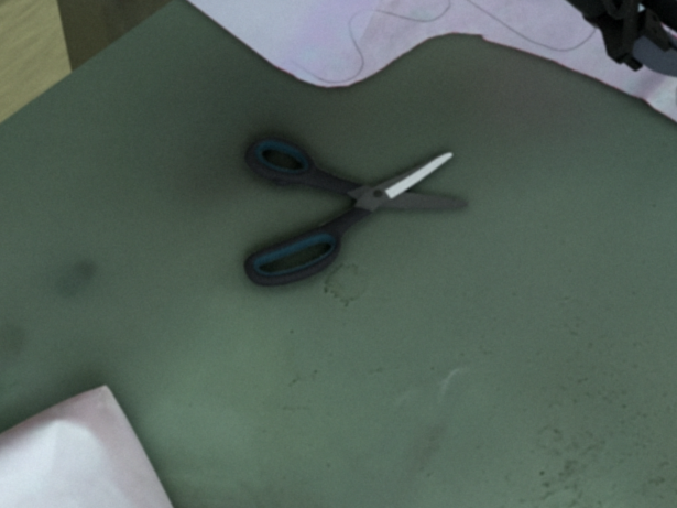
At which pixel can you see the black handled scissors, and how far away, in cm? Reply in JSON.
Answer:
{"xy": [312, 175], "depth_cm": 155.1}

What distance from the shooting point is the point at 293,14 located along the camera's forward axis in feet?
5.489

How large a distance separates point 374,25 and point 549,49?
6.36 inches

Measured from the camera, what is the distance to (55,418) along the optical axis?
1.381m

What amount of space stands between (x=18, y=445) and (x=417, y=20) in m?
0.565

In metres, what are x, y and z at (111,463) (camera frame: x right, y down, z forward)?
(-0.169, 0.156, 1.353)

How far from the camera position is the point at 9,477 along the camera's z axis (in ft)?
4.409

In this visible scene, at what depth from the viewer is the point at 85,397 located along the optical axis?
55.02 inches

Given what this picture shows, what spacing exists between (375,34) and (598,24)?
0.861ft

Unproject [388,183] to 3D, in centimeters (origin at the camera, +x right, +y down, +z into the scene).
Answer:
(4.2, -6.0, 154.9)

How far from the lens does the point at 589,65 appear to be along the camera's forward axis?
1.628 meters

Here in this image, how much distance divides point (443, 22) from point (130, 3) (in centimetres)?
32.2

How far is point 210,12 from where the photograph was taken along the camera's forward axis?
5.502 ft

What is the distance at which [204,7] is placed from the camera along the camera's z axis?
5.517 feet

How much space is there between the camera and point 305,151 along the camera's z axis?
1.566 m
